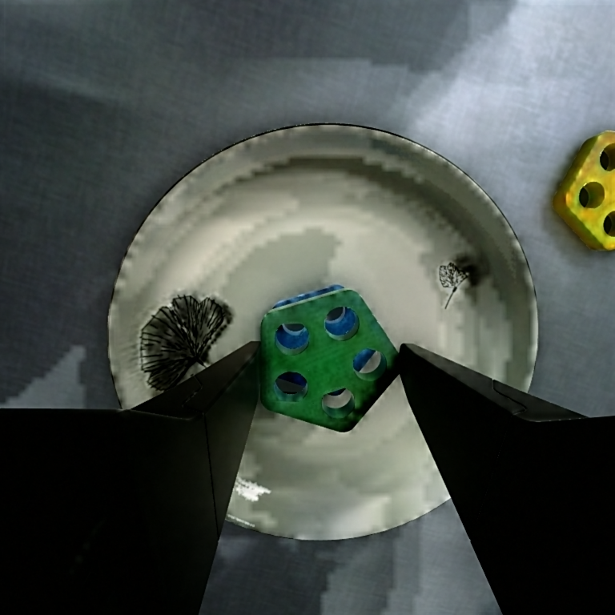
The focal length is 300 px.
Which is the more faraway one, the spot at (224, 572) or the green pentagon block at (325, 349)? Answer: The spot at (224, 572).
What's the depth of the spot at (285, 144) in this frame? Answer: Approx. 0.113 meters.
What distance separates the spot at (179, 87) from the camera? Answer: Approx. 0.134 meters.
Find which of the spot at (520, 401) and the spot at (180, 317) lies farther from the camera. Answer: The spot at (180, 317).
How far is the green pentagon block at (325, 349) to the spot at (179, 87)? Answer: Approx. 0.135 meters.
